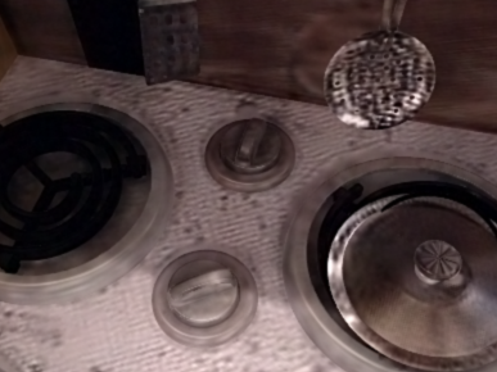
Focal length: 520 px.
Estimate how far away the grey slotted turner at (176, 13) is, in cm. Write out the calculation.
Actual size: about 2.7 cm
Endpoints: (139, 17), (197, 11)
Size in the image = sqrt((197 - 139)^2 + (17 - 11)^2) = 58 px
Distance = focal length * actual size / size in the image = 520 * 2.7 / 58 = 24.2 cm
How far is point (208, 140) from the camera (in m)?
0.32
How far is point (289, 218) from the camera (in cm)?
29.0
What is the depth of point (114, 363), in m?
0.25
